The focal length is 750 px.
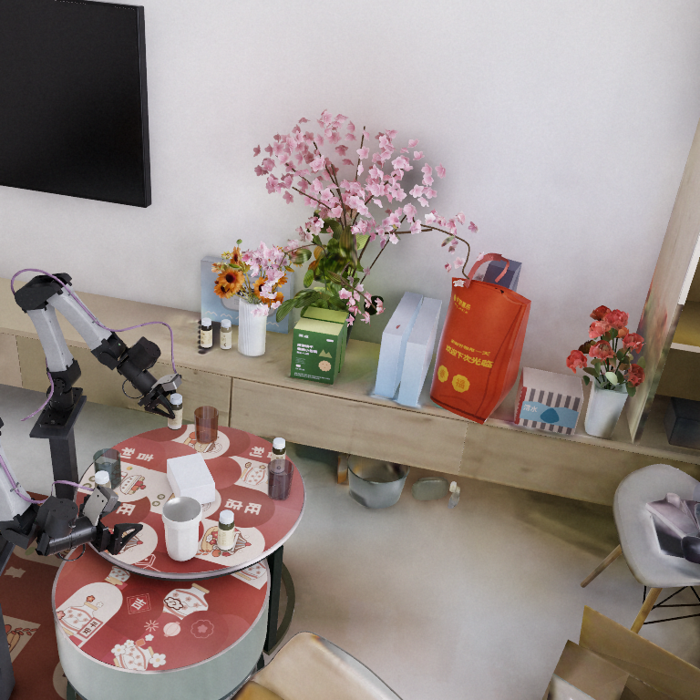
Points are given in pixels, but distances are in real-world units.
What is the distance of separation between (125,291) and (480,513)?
1.58 m

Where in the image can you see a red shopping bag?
(478,334)

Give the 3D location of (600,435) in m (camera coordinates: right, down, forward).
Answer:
(0.779, 0.265, 2.333)

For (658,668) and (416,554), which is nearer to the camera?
(658,668)

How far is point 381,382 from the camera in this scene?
242.3 cm

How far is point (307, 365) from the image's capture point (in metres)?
2.46

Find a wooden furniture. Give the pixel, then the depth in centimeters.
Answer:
[365,431], 250.7 centimeters

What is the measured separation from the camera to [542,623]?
2.24 m

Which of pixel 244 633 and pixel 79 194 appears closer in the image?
pixel 244 633

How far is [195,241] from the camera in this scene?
2749 millimetres

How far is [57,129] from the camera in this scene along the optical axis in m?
2.61

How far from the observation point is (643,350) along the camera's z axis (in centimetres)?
238.9

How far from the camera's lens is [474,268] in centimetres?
230.2

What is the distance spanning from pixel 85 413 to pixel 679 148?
92.61 inches

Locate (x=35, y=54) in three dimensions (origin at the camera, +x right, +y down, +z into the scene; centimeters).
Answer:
(-105.3, -98.9, 250.8)

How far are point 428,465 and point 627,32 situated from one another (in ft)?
4.76

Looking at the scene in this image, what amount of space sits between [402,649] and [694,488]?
3.128ft

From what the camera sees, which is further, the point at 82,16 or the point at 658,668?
the point at 82,16

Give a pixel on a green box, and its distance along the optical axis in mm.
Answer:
(323, 366), 2455 mm

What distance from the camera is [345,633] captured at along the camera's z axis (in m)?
2.15

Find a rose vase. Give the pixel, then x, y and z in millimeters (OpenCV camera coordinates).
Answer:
(607, 410), at (784, 185, 2283)
